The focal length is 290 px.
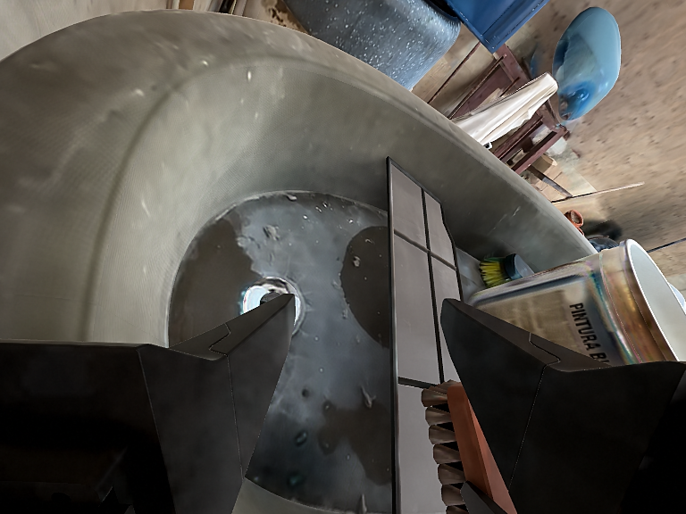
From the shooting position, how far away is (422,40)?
0.736m

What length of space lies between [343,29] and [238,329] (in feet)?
2.779

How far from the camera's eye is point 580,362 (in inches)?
2.43

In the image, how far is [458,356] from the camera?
0.313 feet

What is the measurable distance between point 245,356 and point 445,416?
22.3cm

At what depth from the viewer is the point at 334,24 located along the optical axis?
2.308 ft

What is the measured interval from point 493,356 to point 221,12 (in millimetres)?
1023

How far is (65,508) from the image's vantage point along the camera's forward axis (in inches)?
1.50

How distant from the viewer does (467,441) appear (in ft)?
0.712

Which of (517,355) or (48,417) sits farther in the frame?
(517,355)

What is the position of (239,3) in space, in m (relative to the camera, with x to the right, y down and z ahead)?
(-0.261, -0.643, 0.748)

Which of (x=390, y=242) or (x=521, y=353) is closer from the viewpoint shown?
(x=521, y=353)

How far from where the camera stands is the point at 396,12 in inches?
26.21

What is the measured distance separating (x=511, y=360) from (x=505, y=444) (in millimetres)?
22

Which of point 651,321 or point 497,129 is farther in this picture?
point 497,129

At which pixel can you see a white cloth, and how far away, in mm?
[478, 123], 1222 mm

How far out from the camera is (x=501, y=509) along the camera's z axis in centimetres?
19.2

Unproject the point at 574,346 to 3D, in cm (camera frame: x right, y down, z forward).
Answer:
(23.9, 9.3, 30.1)
